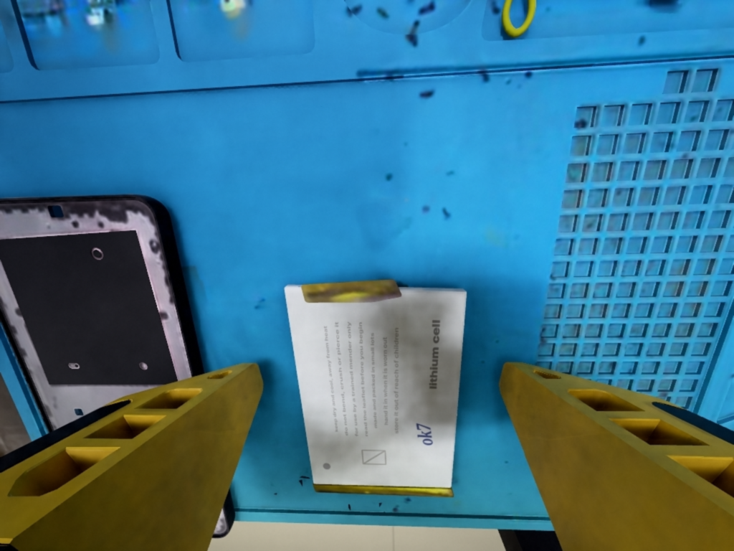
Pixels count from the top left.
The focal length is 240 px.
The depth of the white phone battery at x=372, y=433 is 4.0 inches.
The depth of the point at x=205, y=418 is 2.6 inches.
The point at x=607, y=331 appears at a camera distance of 3.7 inches.
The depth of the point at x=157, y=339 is 3.7 inches.
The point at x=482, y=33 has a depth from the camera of 2.8 inches.
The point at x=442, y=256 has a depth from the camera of 3.5 inches.
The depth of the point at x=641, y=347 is 3.7 inches.
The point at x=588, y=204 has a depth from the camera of 3.3 inches.
